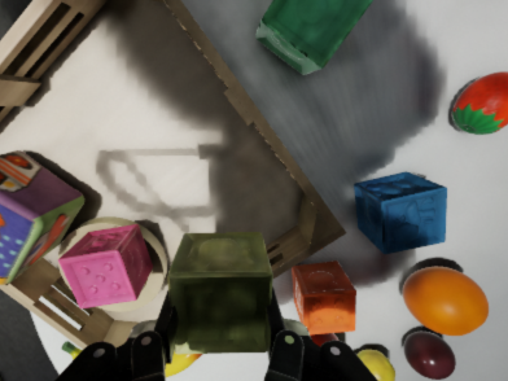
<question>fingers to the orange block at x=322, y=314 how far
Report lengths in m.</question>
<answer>About 0.158m</answer>
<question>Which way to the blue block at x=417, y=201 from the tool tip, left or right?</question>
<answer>Right</answer>
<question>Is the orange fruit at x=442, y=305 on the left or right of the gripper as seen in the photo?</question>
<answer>Right</answer>
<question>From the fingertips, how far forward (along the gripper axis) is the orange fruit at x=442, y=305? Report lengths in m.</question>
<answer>About 0.070m</answer>
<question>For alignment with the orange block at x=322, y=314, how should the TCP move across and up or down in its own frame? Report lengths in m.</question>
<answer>Right: 0.101m, then down: 0.089m</answer>
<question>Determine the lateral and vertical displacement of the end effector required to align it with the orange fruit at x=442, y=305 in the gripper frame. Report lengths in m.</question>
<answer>Right: 0.209m, then down: 0.066m</answer>
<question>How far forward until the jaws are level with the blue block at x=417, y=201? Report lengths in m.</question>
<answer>About 0.076m</answer>
